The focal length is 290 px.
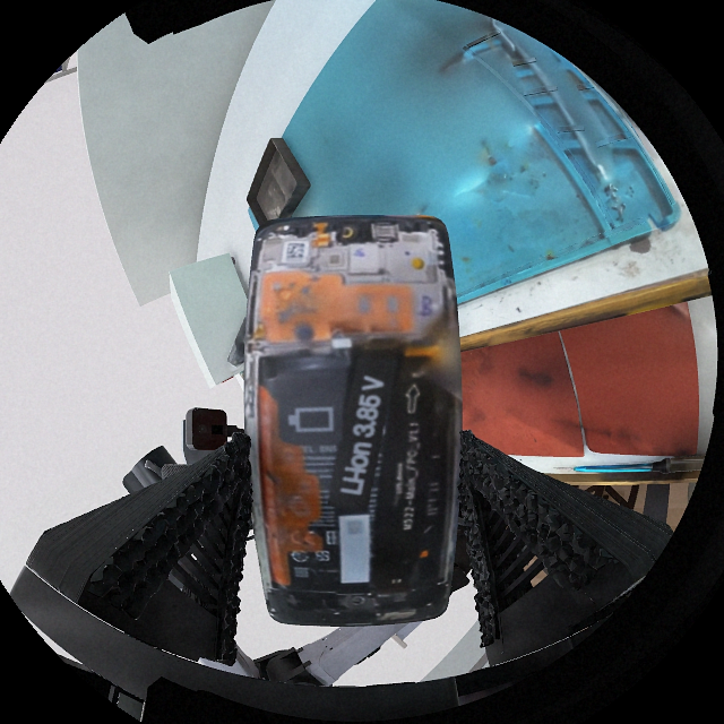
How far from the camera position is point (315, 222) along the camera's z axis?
10.2 centimetres

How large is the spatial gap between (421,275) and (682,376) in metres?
0.23

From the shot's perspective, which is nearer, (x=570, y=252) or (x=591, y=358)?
(x=570, y=252)

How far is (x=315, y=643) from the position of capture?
0.890 feet

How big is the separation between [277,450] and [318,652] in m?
0.40

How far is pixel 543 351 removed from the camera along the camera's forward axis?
219 mm

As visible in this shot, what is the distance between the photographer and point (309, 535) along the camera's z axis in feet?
0.29

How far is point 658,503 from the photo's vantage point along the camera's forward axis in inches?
8.88

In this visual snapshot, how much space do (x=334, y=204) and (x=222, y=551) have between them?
29.2 cm

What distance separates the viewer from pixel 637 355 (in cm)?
15.2

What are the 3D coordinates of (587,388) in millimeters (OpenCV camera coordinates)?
(194, 23, 197)

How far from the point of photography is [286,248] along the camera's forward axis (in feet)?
0.33

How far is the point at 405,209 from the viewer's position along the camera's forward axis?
21.0cm

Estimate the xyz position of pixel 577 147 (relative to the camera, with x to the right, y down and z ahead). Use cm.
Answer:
(12.0, -11.9, 9.8)

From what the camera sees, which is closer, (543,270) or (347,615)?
(347,615)

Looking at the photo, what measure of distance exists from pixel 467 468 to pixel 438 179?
189mm

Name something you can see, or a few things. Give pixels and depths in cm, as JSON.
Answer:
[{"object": "dark tray", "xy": [281, 187], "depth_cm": 31.1}, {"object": "blue screwdriver", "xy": [662, 468], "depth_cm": 14.3}]

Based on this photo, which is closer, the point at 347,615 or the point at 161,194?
the point at 347,615
